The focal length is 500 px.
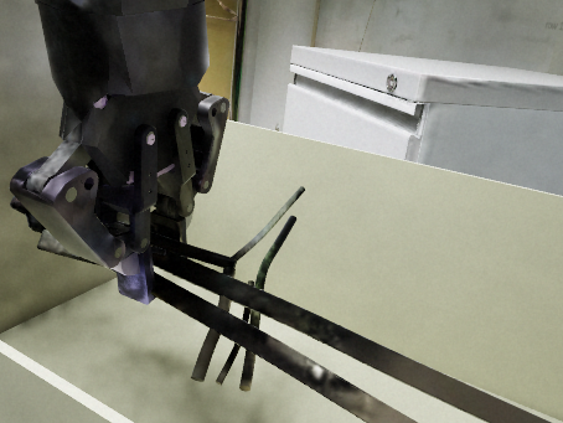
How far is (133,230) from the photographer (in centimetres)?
24.8

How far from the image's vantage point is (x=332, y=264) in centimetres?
45.9

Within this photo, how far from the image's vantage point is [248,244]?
0.971 feet

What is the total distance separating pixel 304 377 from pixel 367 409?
0.032m

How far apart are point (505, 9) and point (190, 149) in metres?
1.477

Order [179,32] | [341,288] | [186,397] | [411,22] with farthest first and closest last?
[411,22] > [341,288] > [186,397] > [179,32]

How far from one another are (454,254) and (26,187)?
1.037 ft

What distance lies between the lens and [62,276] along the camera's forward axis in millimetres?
450

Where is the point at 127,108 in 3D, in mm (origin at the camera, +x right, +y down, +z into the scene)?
(-69, -46, 220)

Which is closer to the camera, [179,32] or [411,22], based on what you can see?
[179,32]

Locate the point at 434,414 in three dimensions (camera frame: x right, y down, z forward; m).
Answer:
(0.114, 0.152, 0.385)

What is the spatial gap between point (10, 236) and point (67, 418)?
0.311 m

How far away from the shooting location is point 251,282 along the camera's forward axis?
296 mm

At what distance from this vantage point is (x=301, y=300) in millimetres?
486

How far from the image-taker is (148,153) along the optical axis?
0.763ft

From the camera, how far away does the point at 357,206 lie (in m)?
0.432

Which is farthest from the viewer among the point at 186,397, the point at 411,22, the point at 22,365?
the point at 411,22

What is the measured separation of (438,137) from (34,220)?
1.378 ft

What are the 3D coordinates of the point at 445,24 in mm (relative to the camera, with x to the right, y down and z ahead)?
(556, -635, 1691)

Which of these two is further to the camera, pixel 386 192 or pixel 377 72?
pixel 377 72

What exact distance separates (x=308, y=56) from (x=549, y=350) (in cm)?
55.4

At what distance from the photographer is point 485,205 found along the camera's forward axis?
0.381 m
